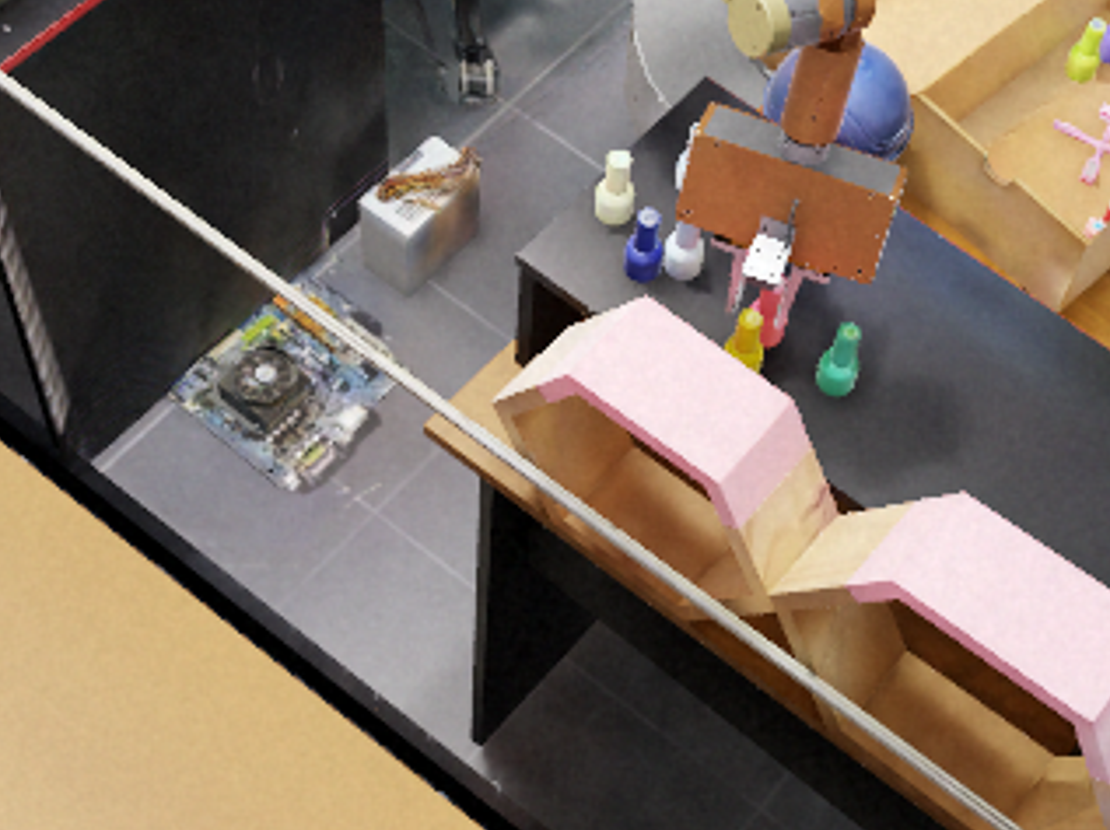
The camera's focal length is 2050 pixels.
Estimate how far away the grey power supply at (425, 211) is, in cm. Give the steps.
Actual size ≈ 22.2 cm
Edges: (364, 267), (479, 162)
Size in pixels = √((479 − 364)² + (267 − 162)²) = 156 px
Depth = focal length × actual size / size in pixels = 2050 × 22.2 / 156 = 291.7 cm
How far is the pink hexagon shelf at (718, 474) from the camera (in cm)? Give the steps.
Actual size ≈ 26.8 cm
Edges: (546, 347), (812, 543)
Size in pixels = √((812 − 546)² + (543 − 347)²) = 330 px
Depth = focal length × actual size / size in pixels = 2050 × 26.8 / 330 = 166.5 cm
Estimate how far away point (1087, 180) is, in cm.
203.5
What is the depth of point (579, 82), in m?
3.090
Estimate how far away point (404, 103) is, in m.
3.022
